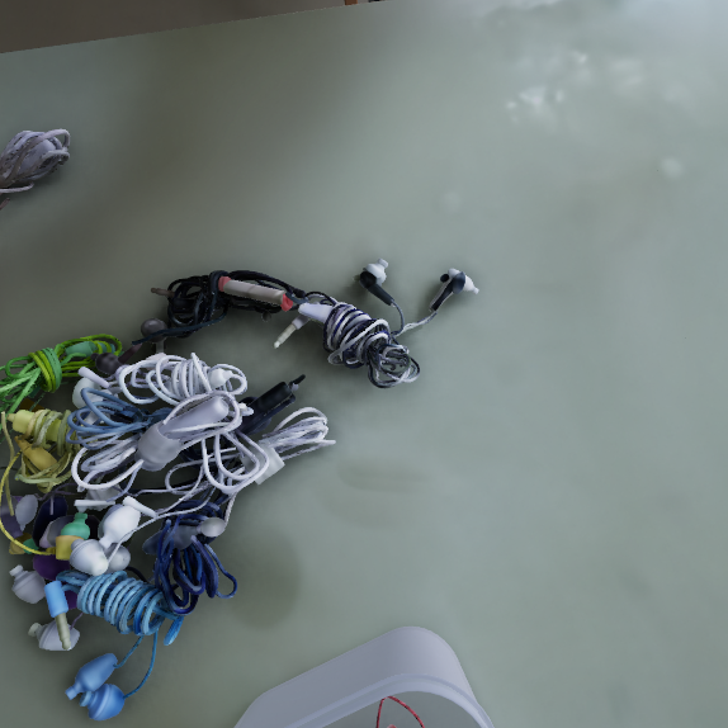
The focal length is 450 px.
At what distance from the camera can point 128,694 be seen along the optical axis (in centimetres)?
20.3

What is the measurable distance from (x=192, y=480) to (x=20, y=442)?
0.241 ft

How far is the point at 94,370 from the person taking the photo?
228mm

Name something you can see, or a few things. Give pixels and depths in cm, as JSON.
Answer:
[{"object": "blue earphones", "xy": [100, 699], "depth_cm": 19.7}, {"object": "yellow earphones", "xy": [52, 421], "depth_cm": 19.9}, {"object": "navy earphones", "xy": [175, 542], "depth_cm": 19.1}, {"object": "wound white earphones", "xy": [156, 363], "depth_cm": 21.8}, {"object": "black earphones", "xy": [214, 292], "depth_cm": 22.7}]

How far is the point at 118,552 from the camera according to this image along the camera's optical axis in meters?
0.188

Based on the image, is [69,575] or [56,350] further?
[56,350]

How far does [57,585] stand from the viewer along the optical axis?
18.5 cm

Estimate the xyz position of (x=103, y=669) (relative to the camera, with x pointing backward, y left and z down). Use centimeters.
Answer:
(-20.4, 11.8, 13.8)

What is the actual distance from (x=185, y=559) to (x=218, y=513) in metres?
0.023

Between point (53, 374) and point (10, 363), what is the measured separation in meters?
0.017

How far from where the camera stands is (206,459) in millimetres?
199

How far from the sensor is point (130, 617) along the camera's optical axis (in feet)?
0.616

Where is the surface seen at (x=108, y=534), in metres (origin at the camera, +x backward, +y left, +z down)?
(-0.185, 0.104, 0.070)

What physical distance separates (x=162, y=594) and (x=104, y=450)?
0.065m

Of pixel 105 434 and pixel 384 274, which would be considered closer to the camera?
pixel 105 434

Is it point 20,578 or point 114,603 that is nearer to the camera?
point 114,603

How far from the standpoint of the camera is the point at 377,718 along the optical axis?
0.194 meters

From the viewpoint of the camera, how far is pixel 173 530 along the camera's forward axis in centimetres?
18.4
